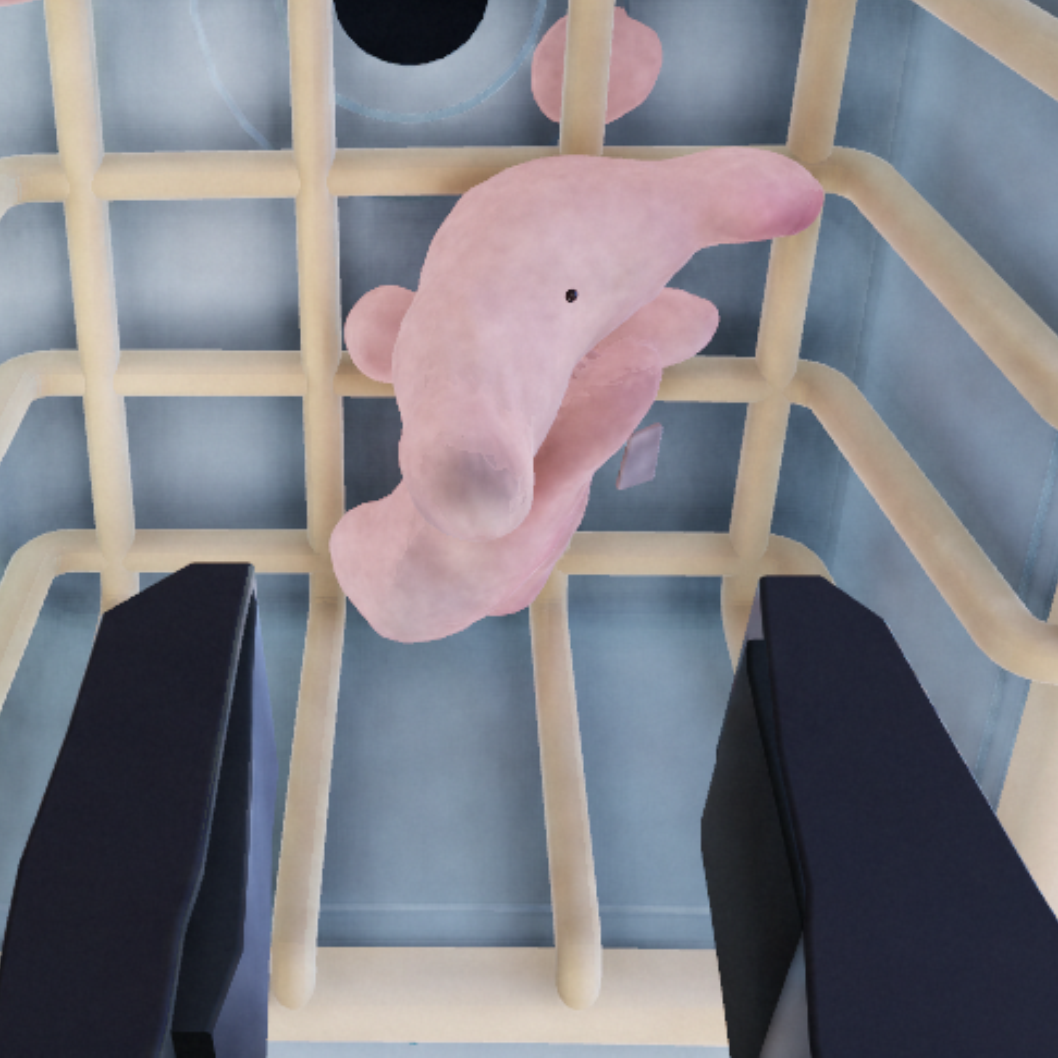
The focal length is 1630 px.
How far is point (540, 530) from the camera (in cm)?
18.0
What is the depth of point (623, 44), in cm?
17.7
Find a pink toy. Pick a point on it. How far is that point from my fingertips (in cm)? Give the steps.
Where the fingertips would meet: pixel (489, 675), depth ≈ 13.3 cm
Pink toy: pixel (499, 447), depth ≈ 15.5 cm
Ahead = object depth - fingertip depth = 15.5 - 13.3 = 2.2 cm
Right of the fingertips ≈ 0.2 cm
Down from the fingertips ≈ -1.8 cm
Straight-line distance = √(ahead² + right² + down²) = √(2.2² + 0.2² + (-1.8)²) = 2.8 cm
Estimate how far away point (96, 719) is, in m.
0.11
